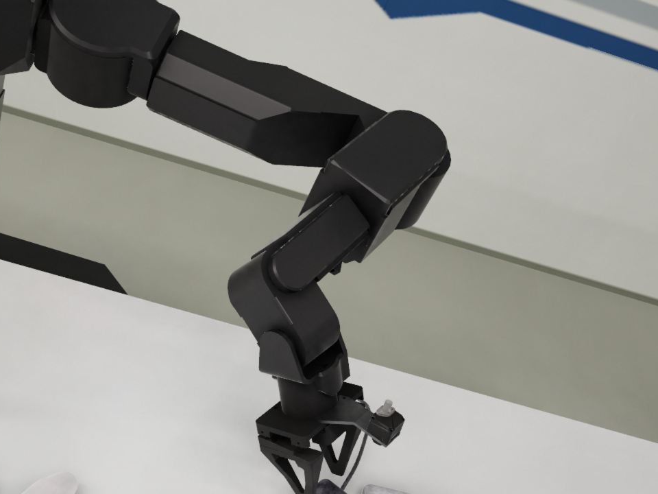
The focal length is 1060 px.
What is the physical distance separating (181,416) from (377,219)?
30.4 centimetres

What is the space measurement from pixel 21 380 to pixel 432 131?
1.712 feet

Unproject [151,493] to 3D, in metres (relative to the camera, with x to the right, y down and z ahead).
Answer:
(-0.180, 0.249, 1.065)

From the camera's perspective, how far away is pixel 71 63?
3.730 feet

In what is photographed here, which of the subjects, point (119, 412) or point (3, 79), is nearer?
point (119, 412)

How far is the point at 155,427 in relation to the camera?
3.692ft

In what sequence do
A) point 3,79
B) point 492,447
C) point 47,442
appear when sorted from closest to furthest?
point 47,442 → point 492,447 → point 3,79

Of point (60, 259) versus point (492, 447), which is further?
point (60, 259)

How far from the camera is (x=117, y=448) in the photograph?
109.1 centimetres

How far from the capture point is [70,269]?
1.928 meters

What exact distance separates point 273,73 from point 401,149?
174 millimetres

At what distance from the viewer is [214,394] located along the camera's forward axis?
118.5cm

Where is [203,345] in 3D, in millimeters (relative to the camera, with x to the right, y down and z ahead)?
(-146, 115, 1233)

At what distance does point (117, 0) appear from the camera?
3.754 ft

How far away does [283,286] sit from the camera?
98.7 centimetres

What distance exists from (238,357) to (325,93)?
32.3cm

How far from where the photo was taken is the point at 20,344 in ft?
3.761

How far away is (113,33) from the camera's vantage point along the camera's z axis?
1.120 m

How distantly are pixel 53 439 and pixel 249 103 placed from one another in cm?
41.0

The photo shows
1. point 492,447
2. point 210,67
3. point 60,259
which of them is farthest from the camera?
point 60,259

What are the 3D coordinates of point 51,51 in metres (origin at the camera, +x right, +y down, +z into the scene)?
(-0.306, -0.214, 1.156)

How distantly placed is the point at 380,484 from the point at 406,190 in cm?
32.9

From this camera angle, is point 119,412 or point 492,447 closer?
point 119,412
